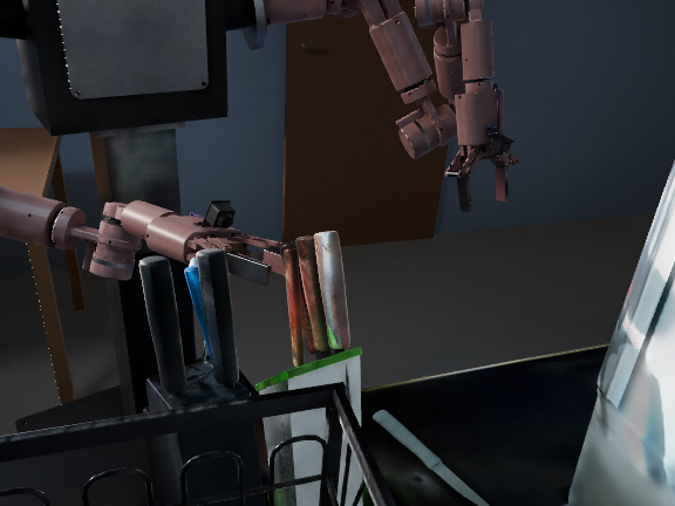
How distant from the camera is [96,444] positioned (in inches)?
12.67

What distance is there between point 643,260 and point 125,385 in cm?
109.7

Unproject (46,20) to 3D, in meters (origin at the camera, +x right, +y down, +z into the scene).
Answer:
(-0.407, -0.324, 0.817)

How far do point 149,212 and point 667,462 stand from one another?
0.619 metres

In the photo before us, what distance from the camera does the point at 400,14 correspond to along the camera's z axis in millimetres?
1035

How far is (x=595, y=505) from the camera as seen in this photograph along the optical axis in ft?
1.845

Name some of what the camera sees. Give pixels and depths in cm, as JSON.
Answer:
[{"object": "black knife", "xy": [220, 336], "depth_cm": 46.1}, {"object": "grey handled knife", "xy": [413, 440], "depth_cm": 68.9}, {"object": "wooden knife", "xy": [295, 330], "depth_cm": 54.5}, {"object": "black dish rack", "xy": [73, 436], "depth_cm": 31.5}]

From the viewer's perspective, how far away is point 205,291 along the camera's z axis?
0.457 m

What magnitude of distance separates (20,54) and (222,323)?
75.4cm

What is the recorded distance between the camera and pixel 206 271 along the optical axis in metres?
0.452

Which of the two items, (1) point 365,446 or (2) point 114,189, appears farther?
(2) point 114,189

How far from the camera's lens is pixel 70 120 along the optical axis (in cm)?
89.1

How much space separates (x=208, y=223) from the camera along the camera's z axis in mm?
677

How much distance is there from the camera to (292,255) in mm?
549

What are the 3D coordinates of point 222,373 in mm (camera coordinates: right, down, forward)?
(-92, 96, 468)

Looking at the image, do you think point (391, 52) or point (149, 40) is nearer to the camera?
point (149, 40)

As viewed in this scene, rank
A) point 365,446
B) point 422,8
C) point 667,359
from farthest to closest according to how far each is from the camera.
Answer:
point 422,8 → point 667,359 → point 365,446

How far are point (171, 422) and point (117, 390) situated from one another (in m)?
1.374
